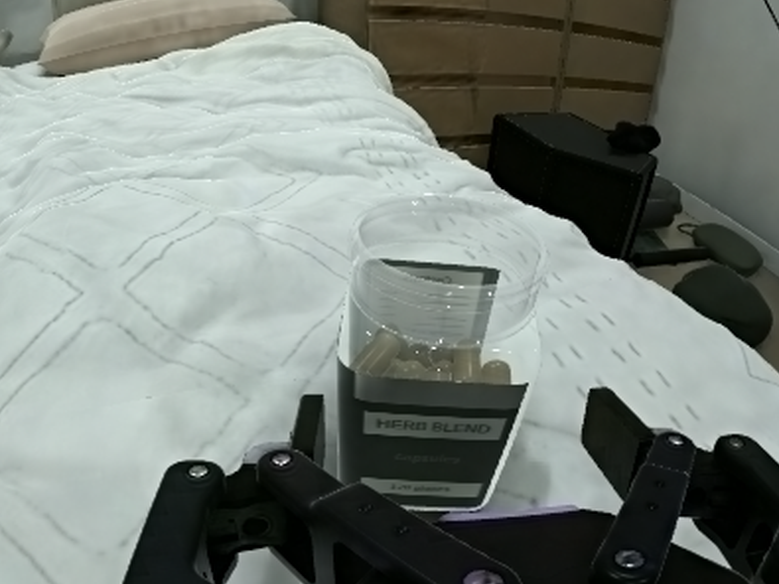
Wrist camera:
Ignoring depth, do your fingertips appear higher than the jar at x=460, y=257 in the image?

No.

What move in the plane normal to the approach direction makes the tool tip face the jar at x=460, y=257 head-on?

Right 0.008 m, up 0.044 m.

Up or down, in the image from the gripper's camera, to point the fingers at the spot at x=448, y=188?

Up.

